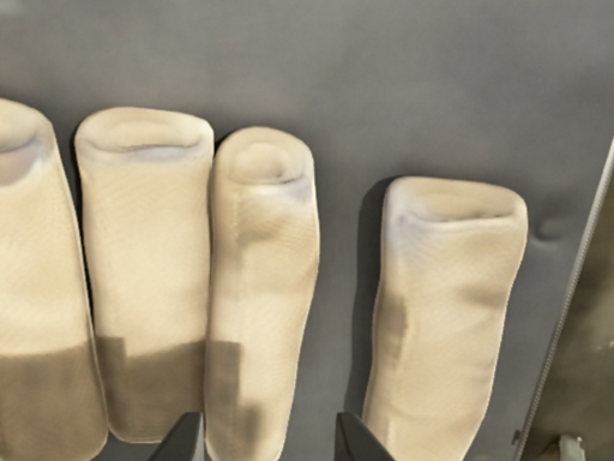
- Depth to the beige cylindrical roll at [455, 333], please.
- 0.221 m
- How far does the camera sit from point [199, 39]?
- 0.184 m
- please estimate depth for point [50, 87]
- 0.191 m
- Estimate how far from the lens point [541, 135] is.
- 0.204 m
